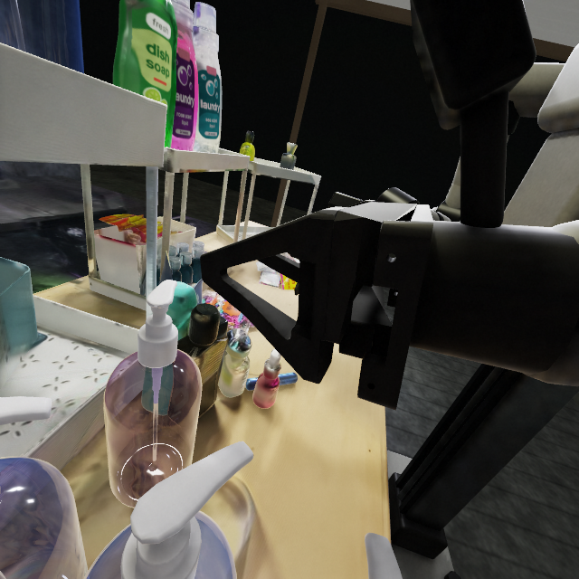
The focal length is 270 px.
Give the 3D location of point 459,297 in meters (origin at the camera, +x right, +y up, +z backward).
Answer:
(0.059, -0.003, -0.094)

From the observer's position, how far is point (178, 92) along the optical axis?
1.449 ft

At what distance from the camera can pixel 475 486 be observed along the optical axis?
0.65 metres

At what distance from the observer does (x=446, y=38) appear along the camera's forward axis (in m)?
0.08

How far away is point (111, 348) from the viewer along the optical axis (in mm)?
380

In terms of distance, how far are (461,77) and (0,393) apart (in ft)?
1.49

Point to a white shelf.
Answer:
(186,164)

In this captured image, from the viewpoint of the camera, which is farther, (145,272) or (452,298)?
(145,272)

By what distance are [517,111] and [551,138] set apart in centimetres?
11.6

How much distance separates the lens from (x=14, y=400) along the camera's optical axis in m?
0.10

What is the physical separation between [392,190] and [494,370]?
1.434 ft

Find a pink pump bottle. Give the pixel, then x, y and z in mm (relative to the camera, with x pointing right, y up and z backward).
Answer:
(146, 444), at (-106, -115, -202)

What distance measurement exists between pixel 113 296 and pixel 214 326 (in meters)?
0.33

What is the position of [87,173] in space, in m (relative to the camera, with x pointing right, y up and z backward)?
(-0.316, 0.182, -0.426)

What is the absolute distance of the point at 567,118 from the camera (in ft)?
1.32

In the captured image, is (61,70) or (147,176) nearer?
(61,70)

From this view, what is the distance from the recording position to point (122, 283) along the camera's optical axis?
0.52 m

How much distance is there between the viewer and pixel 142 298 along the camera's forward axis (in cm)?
48.3

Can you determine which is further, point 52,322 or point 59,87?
point 52,322
